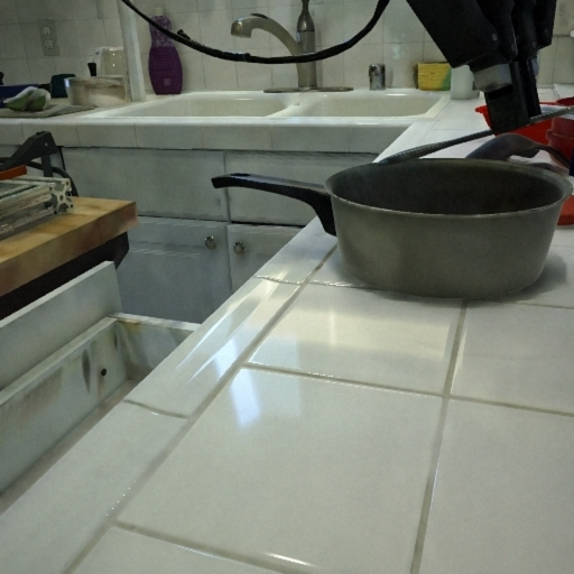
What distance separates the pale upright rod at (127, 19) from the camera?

around 157.9 cm

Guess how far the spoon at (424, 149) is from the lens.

around 39.4 cm

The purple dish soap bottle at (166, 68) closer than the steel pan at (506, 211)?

no

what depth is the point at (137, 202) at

around 133.8 cm

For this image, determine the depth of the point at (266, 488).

around 21.9 cm

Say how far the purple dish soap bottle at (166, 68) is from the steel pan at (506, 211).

around 157.7 cm

